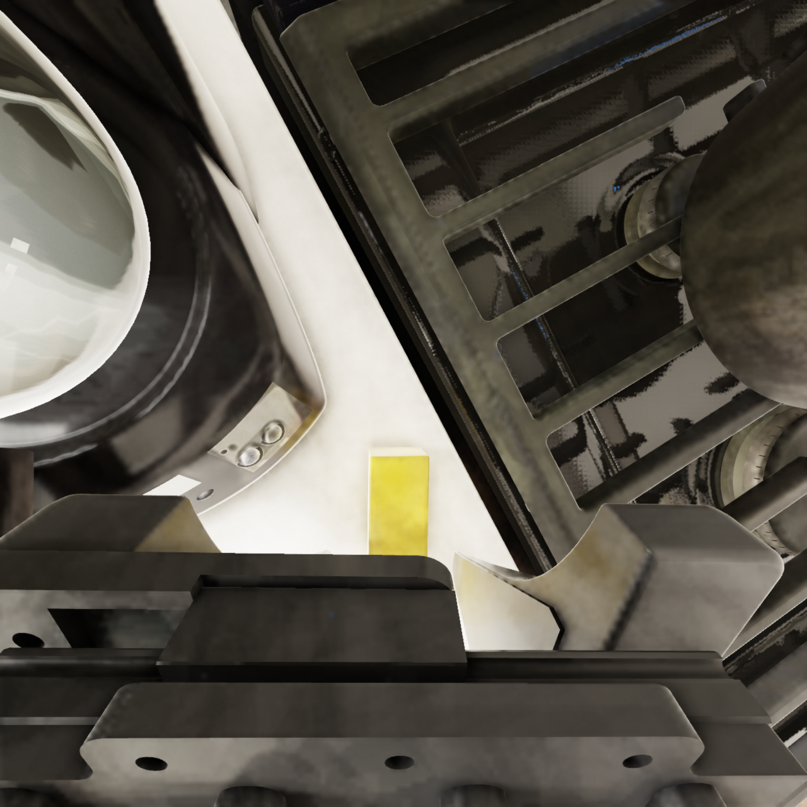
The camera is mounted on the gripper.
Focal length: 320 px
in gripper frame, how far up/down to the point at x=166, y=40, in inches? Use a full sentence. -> The gripper's vertical error to the point at x=166, y=40, expressed in its own frame, is 7.7 in up.
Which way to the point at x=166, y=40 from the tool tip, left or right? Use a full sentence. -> With the gripper as reference, the point at x=166, y=40 sits to the left.
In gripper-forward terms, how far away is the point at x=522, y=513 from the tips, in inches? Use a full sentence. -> Only counting the approach direction, the point at x=522, y=513 is forward of the fingertip plane by 1.5 in.
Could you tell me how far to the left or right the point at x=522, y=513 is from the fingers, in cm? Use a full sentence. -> Lining my fingers up with the point at x=522, y=513 takes a sideways move of 7.5 cm right.
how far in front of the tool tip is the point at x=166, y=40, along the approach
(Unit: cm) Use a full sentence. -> For the fingertips to be even with the point at x=166, y=40, the arm must advance 4.0 cm.
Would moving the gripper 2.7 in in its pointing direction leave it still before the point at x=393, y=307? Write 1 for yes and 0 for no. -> 1
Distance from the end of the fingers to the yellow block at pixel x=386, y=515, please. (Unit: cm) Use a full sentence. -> The straight-line distance between the gripper tips and the yellow block at pixel x=386, y=515 is 2.2 cm.
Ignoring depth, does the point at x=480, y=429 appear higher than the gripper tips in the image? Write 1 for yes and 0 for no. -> 1.
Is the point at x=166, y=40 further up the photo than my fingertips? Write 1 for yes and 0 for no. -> 1.
